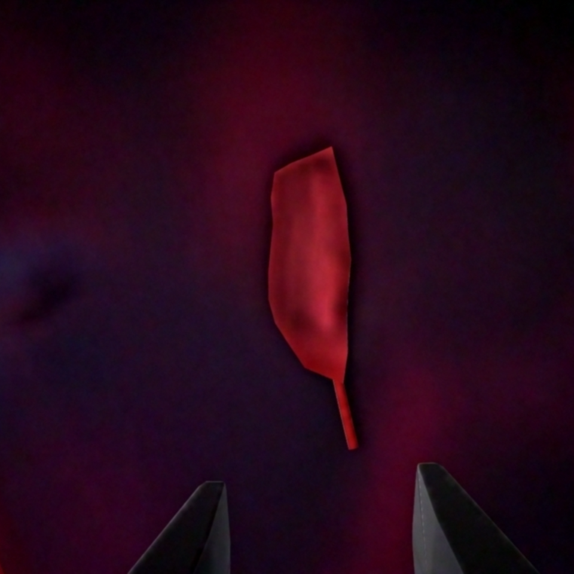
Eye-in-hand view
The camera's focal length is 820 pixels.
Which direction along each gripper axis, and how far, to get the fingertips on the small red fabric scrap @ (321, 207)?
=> 0.0 cm to the right, 1.5 cm up, 6.7 cm forward
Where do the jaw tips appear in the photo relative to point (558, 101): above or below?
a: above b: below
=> b: below
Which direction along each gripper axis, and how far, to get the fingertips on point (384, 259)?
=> 1.3 cm to the right, 0.6 cm up, 6.4 cm forward
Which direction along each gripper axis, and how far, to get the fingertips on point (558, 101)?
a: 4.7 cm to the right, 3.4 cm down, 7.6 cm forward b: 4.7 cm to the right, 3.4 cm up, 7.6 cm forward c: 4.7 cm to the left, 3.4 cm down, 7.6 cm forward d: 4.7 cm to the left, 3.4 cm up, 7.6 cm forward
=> b: 4.7 cm to the right, 3.4 cm up, 7.6 cm forward
